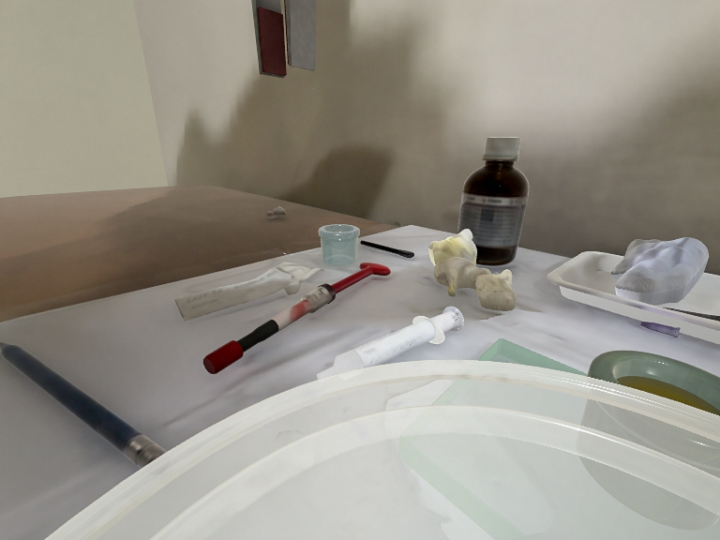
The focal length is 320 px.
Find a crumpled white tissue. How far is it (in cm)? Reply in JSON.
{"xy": [667, 277], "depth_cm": 19.8}
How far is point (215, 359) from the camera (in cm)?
14.0
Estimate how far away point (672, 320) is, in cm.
18.0
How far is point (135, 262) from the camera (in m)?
0.28
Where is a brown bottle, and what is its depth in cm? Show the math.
Pixel: (498, 186)
Edges: (485, 265), (499, 161)
Size in the image = √((499 - 485)² + (265 - 161)²) = 105 px
Actual size ≈ 8.6 cm
Distance = focal length × actual size / size in the image = 320 × 8.6 / 105 = 26.2 cm
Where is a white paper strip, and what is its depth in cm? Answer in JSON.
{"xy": [268, 283], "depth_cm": 22.7}
